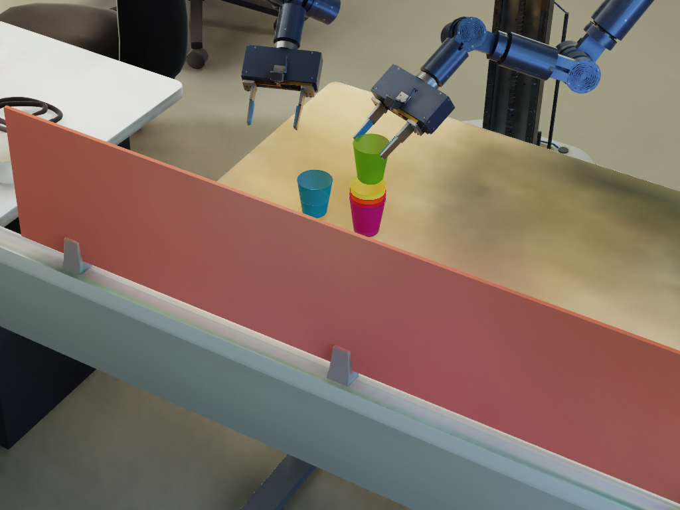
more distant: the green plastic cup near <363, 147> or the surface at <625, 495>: green plastic cup near <363, 147>
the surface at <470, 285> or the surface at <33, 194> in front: surface at <470, 285>
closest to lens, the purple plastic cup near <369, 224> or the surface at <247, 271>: surface at <247, 271>
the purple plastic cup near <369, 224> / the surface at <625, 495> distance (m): 0.9
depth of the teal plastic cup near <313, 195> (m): 2.9
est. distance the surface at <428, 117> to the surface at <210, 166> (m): 1.7
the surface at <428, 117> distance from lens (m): 2.8
